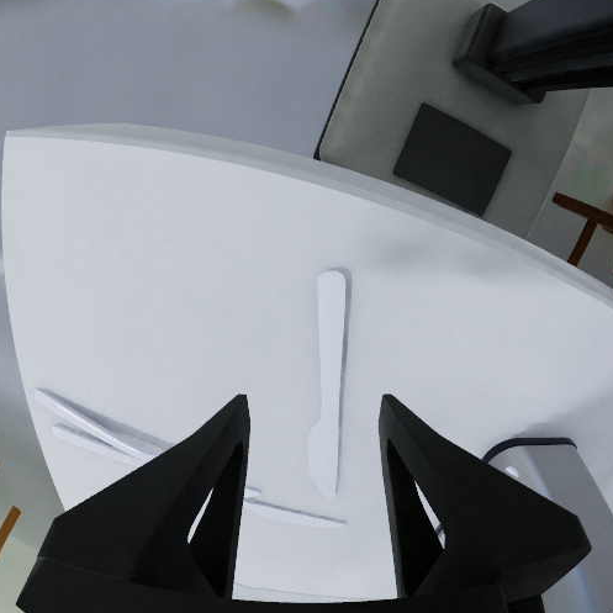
Between the spot at pixel 490,33 and the white knife at 333,336, the distance is 60.0 centimetres.
The actual distance between the spot at pixel 558,49 and the spot at pixel 363,96 is close to 35.2 centimetres.
With the spot at pixel 479,556 set to zero depth, the spot at pixel 374,168 sits at 58.2 centimetres.
Between the spot at pixel 89,423 and the spot at pixel 374,168, the distance is 59.6 centimetres.
Of the white knife at 333,336 and the spot at pixel 89,423, the one nearer the lens is the white knife at 333,336.
The camera sees the spot at pixel 363,96 at a depth of 56.6 centimetres.
